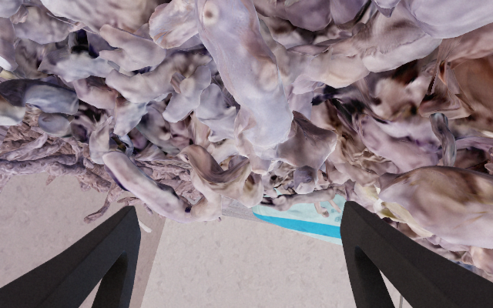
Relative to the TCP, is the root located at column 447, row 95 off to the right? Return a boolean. true
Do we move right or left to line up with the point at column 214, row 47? left
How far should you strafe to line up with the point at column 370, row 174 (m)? right by 0.165 m
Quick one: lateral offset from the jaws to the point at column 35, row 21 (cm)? left by 20.9 cm
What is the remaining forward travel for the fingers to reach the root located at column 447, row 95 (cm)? 16.3 cm
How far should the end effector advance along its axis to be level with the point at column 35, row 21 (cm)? 29.5 cm
